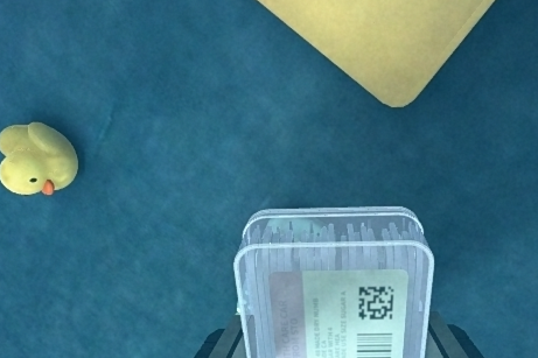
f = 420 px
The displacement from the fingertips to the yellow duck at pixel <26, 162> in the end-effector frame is 14.9 cm to the left, 6.0 cm up and 6.4 cm forward.
